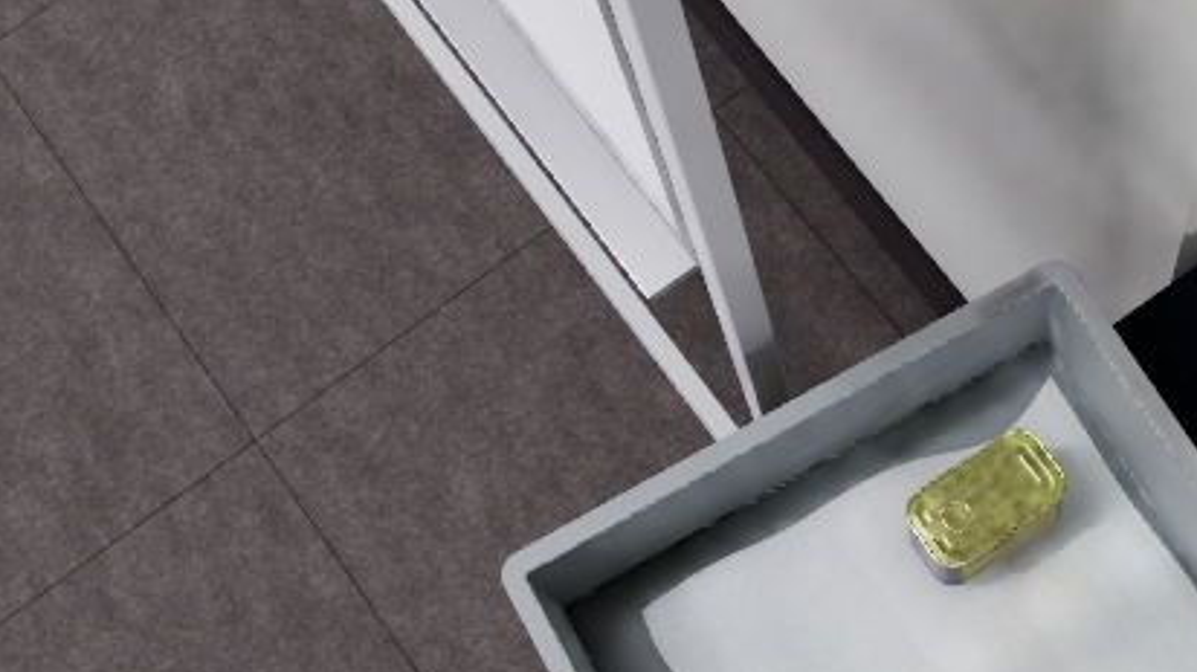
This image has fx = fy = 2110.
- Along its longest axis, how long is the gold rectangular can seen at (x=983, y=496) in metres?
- It measures roughly 0.1 m.
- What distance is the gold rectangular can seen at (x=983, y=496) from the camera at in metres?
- 1.3 m.
